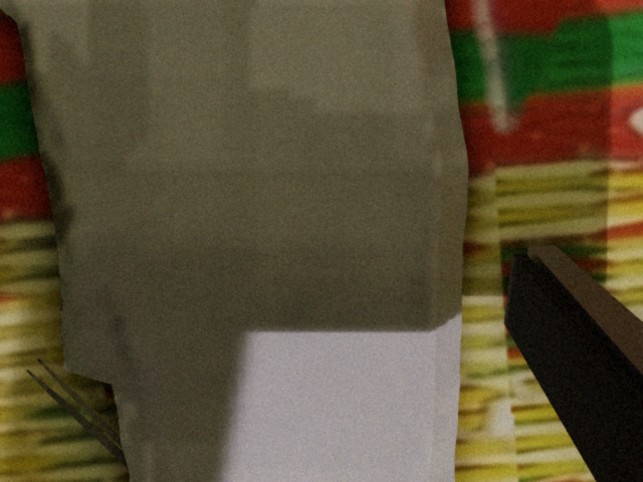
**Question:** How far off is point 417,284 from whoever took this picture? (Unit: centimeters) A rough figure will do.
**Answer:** About 10 centimeters.

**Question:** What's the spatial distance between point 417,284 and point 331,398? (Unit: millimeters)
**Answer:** Best guess: 24 millimeters.

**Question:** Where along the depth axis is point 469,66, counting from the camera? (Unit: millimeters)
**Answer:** It's 101 millimeters away.

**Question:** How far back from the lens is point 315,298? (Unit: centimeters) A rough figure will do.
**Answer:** The camera is 10 centimeters from point 315,298.

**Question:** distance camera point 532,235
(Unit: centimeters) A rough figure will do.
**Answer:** Its depth is about 10 centimeters.

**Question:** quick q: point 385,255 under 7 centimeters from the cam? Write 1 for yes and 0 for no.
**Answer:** 0

